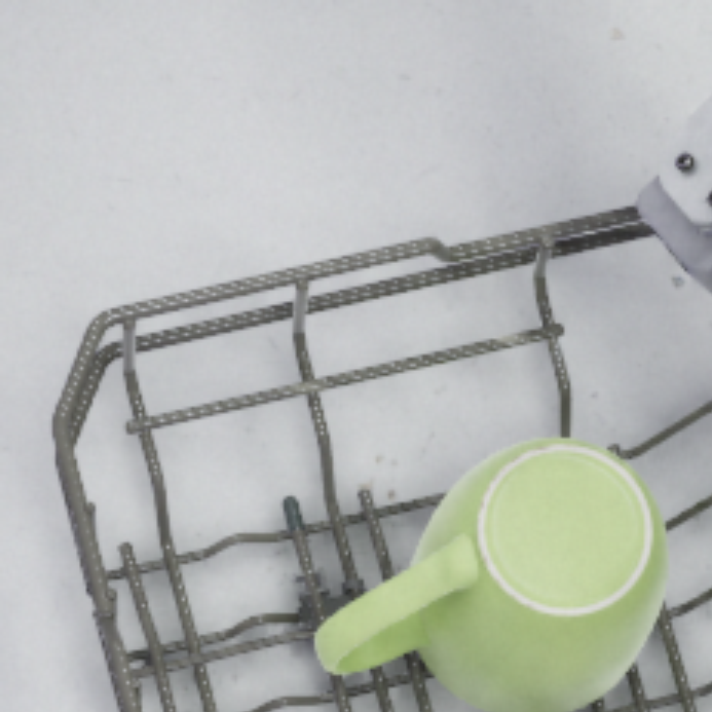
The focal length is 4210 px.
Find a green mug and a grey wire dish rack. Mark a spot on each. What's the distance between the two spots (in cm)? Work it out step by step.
Green mug: pixel (488, 608), depth ≈ 132.7 cm
Grey wire dish rack: pixel (106, 614), depth ≈ 131.8 cm
Offset across the image ≈ 11.9 cm
Depth offset = 132.7 − 131.8 = 0.9 cm
Total distance = √(offset across the image² + depth offset²) = √(11.9² + 0.9²) = 11.9 cm
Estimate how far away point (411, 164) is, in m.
1.480
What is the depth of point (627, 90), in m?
1.500
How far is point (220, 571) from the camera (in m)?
1.429
